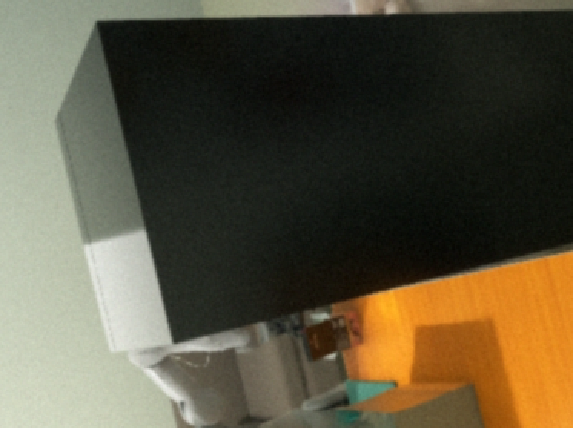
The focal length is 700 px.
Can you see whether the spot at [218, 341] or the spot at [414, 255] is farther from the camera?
The spot at [218, 341], by depth.
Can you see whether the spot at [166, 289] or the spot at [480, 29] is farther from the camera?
The spot at [480, 29], by depth.
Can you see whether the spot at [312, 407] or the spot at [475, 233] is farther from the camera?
The spot at [312, 407], by depth.
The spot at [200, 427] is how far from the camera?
About 228 centimeters.
